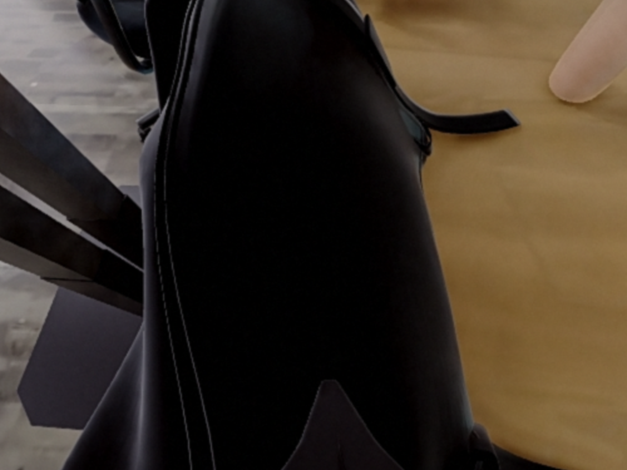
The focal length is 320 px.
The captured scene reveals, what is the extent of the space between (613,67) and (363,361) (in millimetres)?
399

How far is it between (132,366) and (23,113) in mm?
335

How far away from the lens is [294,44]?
0.182 metres

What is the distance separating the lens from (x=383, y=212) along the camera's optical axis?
0.587 ft

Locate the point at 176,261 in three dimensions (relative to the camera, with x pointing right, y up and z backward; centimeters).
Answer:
(-4.4, -0.8, -10.3)

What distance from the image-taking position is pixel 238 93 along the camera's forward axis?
13.7cm

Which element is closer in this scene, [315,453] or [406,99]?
[315,453]

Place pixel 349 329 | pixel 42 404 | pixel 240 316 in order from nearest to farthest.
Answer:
pixel 240 316 < pixel 349 329 < pixel 42 404

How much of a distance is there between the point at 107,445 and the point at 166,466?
2.49 inches

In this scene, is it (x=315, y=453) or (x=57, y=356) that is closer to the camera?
(x=315, y=453)

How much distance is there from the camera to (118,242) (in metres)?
0.566

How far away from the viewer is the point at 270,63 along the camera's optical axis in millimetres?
160

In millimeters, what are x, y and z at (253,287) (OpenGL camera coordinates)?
(-19, -17, -102)

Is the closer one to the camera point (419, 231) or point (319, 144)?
point (319, 144)

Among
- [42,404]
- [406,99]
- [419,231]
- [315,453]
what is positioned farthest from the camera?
[42,404]

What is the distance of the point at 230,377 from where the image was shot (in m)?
0.092

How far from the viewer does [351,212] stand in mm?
161

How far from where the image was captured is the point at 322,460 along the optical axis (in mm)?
57

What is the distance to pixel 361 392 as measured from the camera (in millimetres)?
105

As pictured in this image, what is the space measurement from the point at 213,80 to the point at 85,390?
843 millimetres

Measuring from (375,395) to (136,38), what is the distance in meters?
1.073

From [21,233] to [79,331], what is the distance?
0.541m

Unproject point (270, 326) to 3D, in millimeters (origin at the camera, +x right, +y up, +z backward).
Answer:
(-13, -28, -98)
